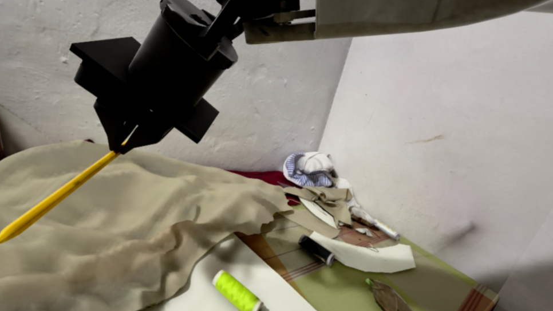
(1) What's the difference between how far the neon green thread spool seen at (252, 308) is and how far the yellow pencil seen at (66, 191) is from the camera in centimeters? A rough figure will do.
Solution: 5 centimetres, approximately.
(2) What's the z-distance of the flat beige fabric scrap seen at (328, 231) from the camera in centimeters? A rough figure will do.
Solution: The camera is 43 centimetres from the flat beige fabric scrap seen at (328, 231).
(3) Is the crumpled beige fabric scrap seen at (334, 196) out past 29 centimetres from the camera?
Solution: Yes.
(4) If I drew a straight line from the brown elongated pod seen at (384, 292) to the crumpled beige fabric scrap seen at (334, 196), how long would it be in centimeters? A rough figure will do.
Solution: My estimate is 32 centimetres.
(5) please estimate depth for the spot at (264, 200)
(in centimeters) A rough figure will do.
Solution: Estimated at 42 centimetres.
